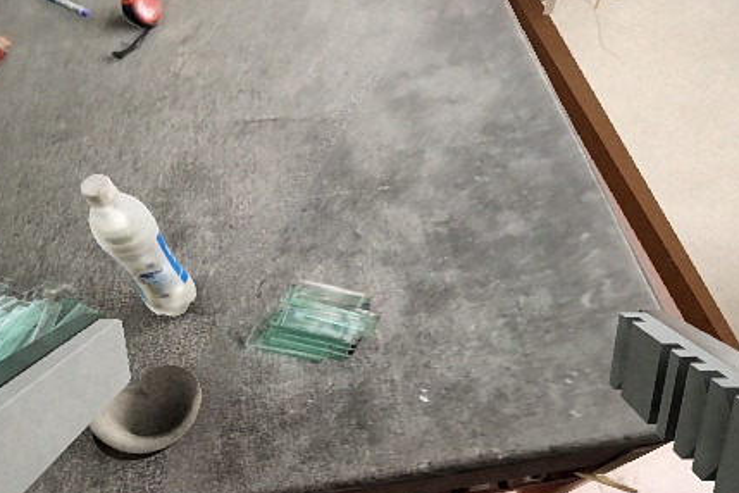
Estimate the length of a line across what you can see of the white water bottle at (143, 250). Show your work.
True span: about 5.3 cm
Edge pixels: (120, 266), (163, 238)
Apparent span = sqrt((163 - 120)^2 + (266 - 238)^2) = 51 px
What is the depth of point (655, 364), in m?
0.069
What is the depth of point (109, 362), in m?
0.076
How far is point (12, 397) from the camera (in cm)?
5.6
